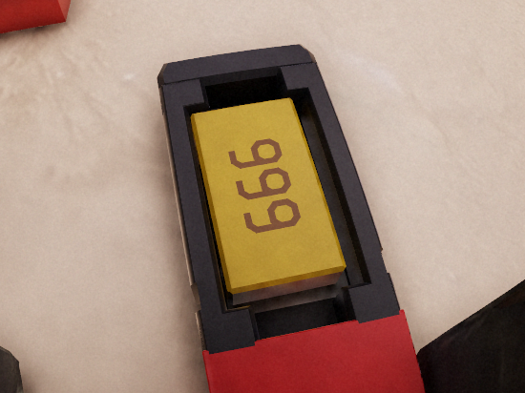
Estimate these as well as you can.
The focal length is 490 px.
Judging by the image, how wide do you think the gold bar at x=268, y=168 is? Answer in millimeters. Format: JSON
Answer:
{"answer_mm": 22}
